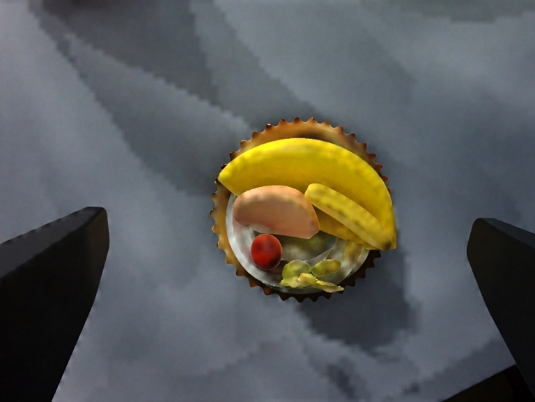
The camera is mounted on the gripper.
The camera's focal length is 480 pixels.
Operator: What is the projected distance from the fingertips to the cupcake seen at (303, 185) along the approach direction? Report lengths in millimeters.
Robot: About 39 mm along the axis.
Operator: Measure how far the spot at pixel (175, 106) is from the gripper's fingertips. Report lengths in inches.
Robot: Around 4.6 in, I'd say.
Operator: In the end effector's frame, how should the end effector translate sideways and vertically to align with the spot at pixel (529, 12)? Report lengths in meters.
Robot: It's 0.117 m to the right and 0.039 m up.
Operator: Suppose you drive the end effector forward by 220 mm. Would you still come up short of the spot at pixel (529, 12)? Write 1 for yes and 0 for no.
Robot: 0
